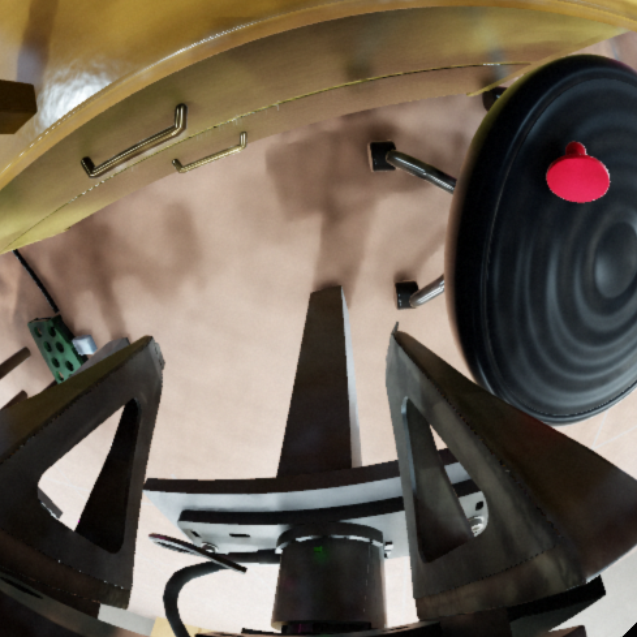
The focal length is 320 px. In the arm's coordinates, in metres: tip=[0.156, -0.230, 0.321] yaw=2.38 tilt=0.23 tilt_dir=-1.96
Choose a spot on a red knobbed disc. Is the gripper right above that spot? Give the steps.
Red knobbed disc: at (580, 179)
Going straight down, the gripper lands at: (320, 208)
Error right in the image ≈ 0.161 m
Error up in the image ≈ 0.062 m
Image right, in the arm's axes = (cos(yaw), sin(yaw)) = (cos(2.38), sin(2.38)) = (-0.724, 0.690)
Image up, in the arm's axes = (-sin(yaw), cos(yaw)) = (-0.690, -0.724)
Move = error right × image right + error up × image up = 0.161 × (-0.724, 0.690) + 0.062 × (-0.690, -0.724) = (-0.159, 0.066) m
Goal = tip + move = (0.156, -0.230) + (-0.159, 0.066) = (-0.003, -0.164) m
Length of the move = √((-0.159)² + 0.066²) = 0.172 m
Lined up (within 0.02 m)? 0.172 ≥ 0.02, so no
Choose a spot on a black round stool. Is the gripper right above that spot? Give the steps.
Black round stool: at (599, 328)
Going straight down, the gripper lands at: (320, 208)
Error right in the image ≈ 0.253 m
Error up in the image ≈ -0.049 m
Image right, in the arm's axes = (cos(yaw), sin(yaw)) = (cos(2.38), sin(2.38)) = (-0.724, 0.690)
Image up, in the arm's axes = (-sin(yaw), cos(yaw)) = (-0.690, -0.724)
Move = error right × image right + error up × image up = 0.253 × (-0.724, 0.690) + (-0.049) × (-0.690, -0.724) = (-0.149, 0.210) m
Goal = tip + move = (0.156, -0.230) + (-0.149, 0.210) = (0.007, -0.020) m
Length of the move = √((-0.149)² + 0.210²) = 0.257 m
Lined up (within 0.02 m)? 0.257 ≥ 0.02, so no
